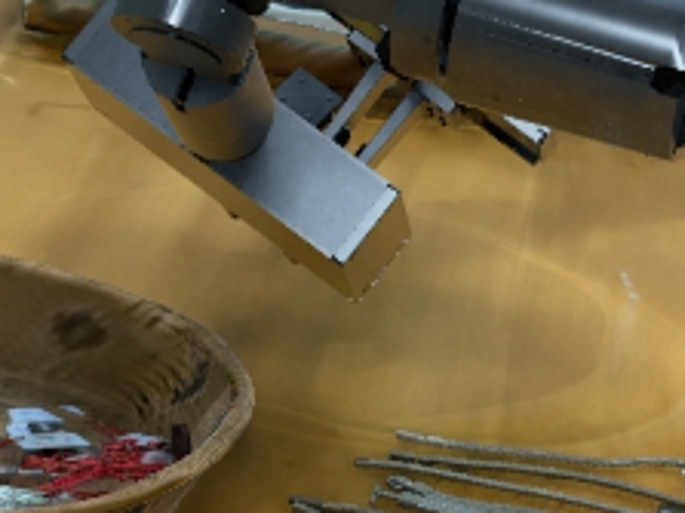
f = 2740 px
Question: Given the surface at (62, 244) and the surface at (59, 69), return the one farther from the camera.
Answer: the surface at (59, 69)

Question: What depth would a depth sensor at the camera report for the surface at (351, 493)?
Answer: 4.2 feet

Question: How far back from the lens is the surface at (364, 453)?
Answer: 4.3 feet

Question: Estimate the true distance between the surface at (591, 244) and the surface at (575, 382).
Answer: 0.7 feet

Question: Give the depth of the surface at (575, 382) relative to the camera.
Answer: 4.7 feet

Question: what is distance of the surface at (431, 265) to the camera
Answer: 5.1 feet

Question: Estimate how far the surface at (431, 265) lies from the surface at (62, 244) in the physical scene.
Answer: 0.7 feet

